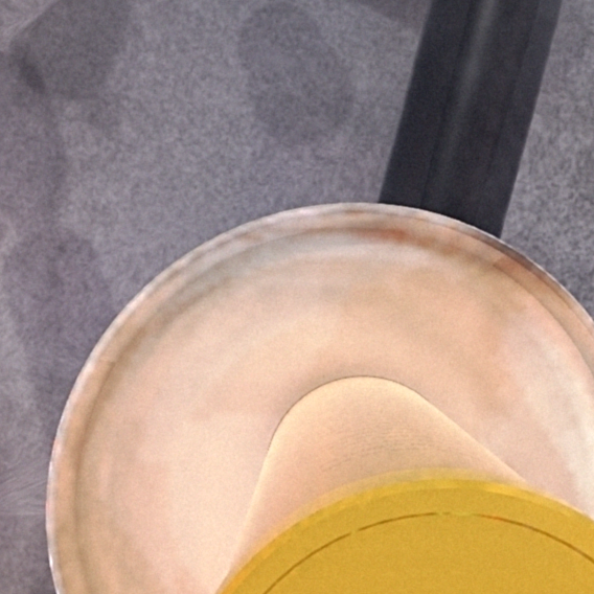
How far does point column 460, row 453 lie from the point of view of this shot? 0.147 m from the camera.
How far does point column 502, row 356 lie from the point of view of this shot? 0.309 m from the camera.
How far does point column 488, row 325 lie from the point of view of this shot? 0.309 m from the camera.
How far does point column 316, row 459 lie from the point of view of this shot? 0.162 m from the camera.
